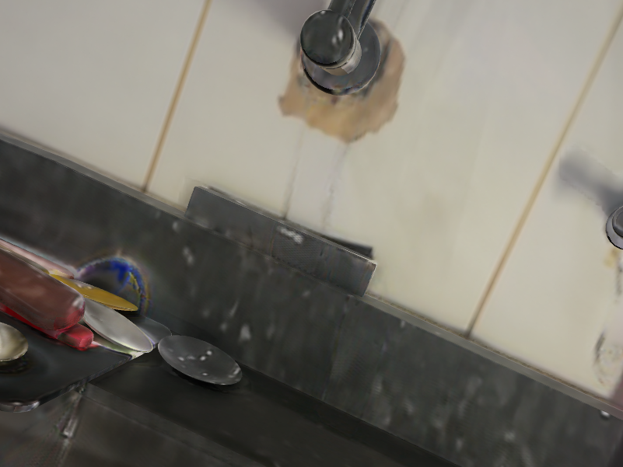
Could you estimate how far the serving spoon at [115, 322] is from the camera? Measure in centimeters. Digits only. -> 41.8
Compared with the knife at [45, 309], is the black rectangular block at [341, 269] farther from the camera? -> Yes
Determine whether the spot at pixel [219, 232] is positioned farther from the camera than the spot at pixel [44, 322]. -> Yes
Say the depth of the spot at pixel [30, 463]. Measure in centimeters. Digits only. -> 36.4
In this picture, how far from the camera is the spot at pixel [82, 449]? Measure in centimeters. Digits only. -> 35.9
What's the depth of the spot at pixel [145, 347] in this frame? Measure in centimeters. Digits only. -> 40.4
Which is nearest the camera out of the spot at pixel [217, 350] and the spot at pixel [9, 404]? -> spot at pixel [9, 404]
